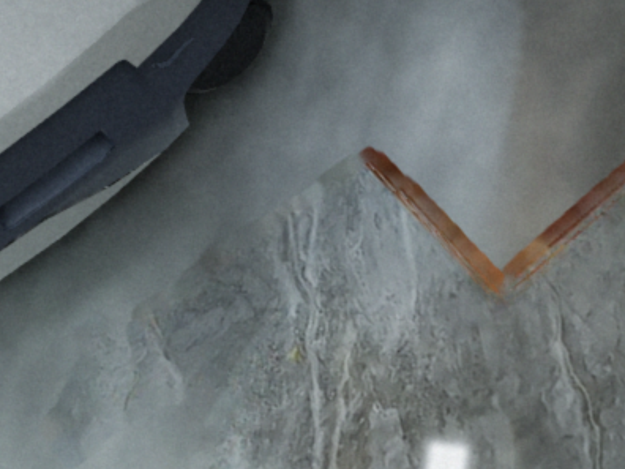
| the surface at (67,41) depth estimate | 1.8m |
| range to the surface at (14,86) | 1.8m |
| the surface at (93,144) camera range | 1.9m |
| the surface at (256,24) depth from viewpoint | 2.0m |
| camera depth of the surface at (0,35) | 1.8m |
